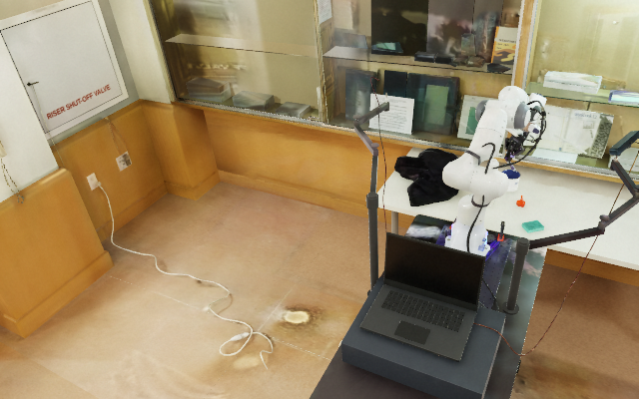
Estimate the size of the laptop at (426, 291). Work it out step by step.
Real span ≈ 35.6 cm
Edge pixels: (411, 346), (439, 245)
Span in pixels = √((439 - 411)² + (346 - 245)²) = 105 px
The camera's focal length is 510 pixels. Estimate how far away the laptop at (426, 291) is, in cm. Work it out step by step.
Depth = focal length × real span / span in pixels = 510 × 35.6 / 105 = 172.9 cm
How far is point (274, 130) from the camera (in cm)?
393.4
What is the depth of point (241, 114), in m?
3.61
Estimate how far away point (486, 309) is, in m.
1.84
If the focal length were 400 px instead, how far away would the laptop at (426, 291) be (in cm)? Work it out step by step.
Depth = focal length × real span / span in pixels = 400 × 35.6 / 105 = 135.6 cm
